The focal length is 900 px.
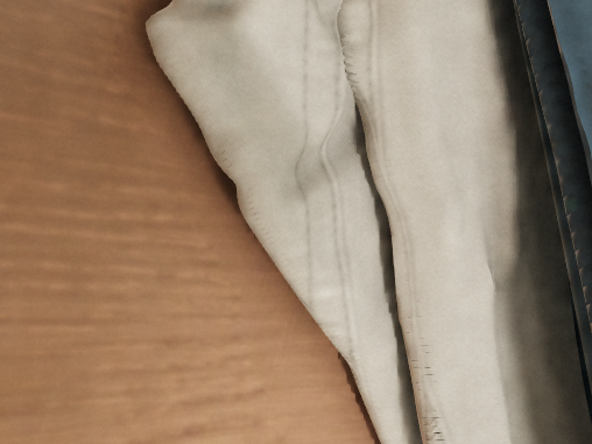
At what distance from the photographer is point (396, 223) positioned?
20.8cm

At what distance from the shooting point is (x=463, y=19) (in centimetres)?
20.5

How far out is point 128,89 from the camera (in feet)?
0.652

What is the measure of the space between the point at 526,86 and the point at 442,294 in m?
0.059

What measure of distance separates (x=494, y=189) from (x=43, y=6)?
0.105 metres

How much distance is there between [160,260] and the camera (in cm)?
19.9

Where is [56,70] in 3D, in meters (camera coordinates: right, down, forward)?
(-0.047, -0.030, 0.187)

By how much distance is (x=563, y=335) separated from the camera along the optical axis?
23.5cm

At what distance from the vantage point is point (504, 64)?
0.710 ft

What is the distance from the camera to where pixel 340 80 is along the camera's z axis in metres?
0.204

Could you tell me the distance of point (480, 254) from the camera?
0.681ft

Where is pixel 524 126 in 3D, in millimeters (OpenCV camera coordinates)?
(58, -24, 222)

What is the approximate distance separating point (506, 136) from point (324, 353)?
2.86 inches

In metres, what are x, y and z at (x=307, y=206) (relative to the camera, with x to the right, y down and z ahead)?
(0.003, -0.003, 0.204)

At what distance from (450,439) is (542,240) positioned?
0.058 m

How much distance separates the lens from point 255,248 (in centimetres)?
21.9
